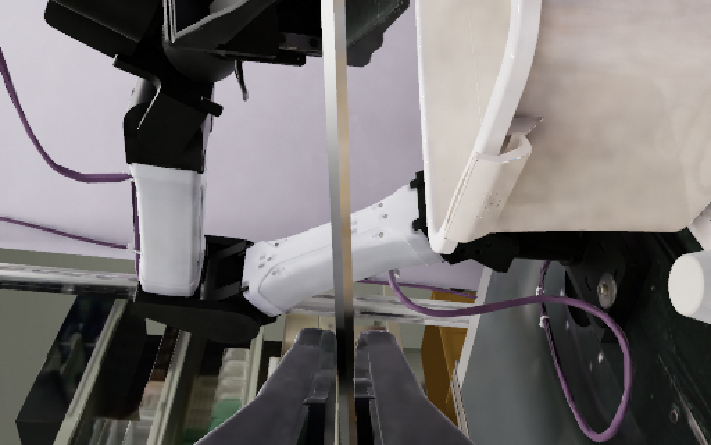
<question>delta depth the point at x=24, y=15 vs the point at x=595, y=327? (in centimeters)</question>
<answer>22.5 cm.</answer>
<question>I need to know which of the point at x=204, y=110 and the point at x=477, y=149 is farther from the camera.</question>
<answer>The point at x=204, y=110.</answer>
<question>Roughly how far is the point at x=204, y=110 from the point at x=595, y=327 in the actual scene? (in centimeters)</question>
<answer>37.4 cm.</answer>
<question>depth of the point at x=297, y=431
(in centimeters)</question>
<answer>9.2 cm.</answer>
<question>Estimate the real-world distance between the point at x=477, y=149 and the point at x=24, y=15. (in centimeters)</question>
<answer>67.0 cm.</answer>
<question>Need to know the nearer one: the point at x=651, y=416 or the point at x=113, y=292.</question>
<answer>The point at x=651, y=416.</answer>
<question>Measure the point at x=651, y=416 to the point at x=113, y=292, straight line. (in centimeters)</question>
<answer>81.9 cm.</answer>
